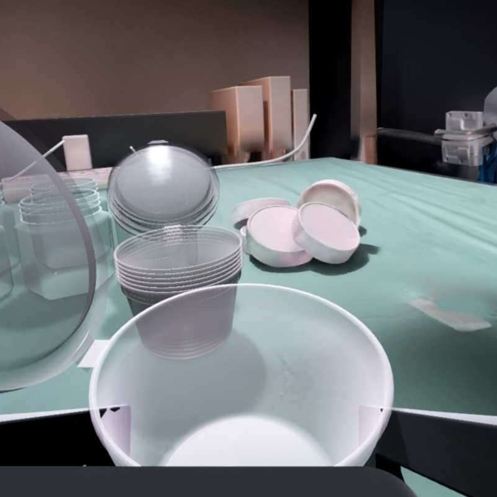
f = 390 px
Question: How big is the sideways gap from the hand to the screw cap @ (267,222), and which way in mm?
Answer: 14 mm right

Question: The screw cap @ (267,222) — depth in mm?
Answer: 334 mm

Question: how far is the screw cap @ (267,222) off the gripper line vertically in the hand cam
Give it in mm.
Answer: 59 mm up

